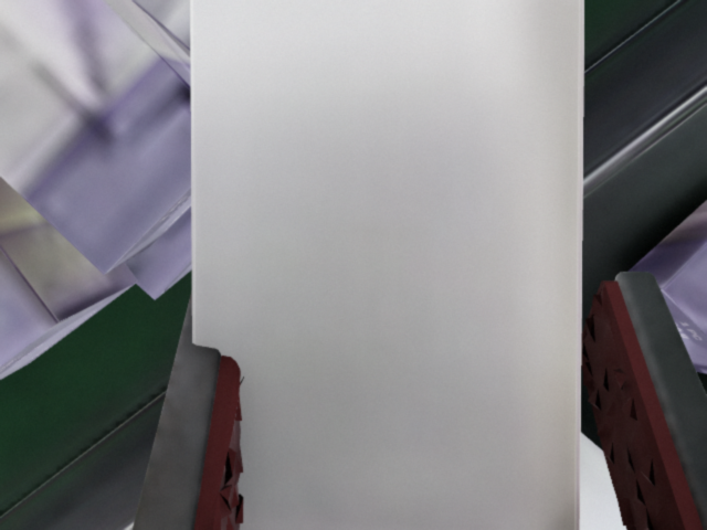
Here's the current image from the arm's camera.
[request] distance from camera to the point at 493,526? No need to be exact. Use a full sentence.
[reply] From the lens, the point at 493,526 is about 0.09 m away.
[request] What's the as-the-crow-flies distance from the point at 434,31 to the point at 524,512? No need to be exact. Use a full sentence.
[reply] Measured in 3D, the distance from the point at 434,31 to the point at 524,512 is 0.06 m.
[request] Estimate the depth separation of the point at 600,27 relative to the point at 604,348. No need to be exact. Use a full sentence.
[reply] Taking the point at 604,348 as the reference, the point at 600,27 is farther away by 0.21 m.
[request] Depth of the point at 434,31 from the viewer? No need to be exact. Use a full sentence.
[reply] The distance from the camera to the point at 434,31 is 0.09 m.
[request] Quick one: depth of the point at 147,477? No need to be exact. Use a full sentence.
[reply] From the viewpoint of this photo, the point at 147,477 is 0.08 m away.
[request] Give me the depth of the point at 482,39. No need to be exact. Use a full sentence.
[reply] The camera is separated from the point at 482,39 by 0.09 m.
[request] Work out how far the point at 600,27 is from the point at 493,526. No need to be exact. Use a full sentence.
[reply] The estimated distance from the point at 493,526 to the point at 600,27 is 0.27 m.
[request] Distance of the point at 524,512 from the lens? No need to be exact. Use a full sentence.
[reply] From the lens, the point at 524,512 is about 0.09 m away.
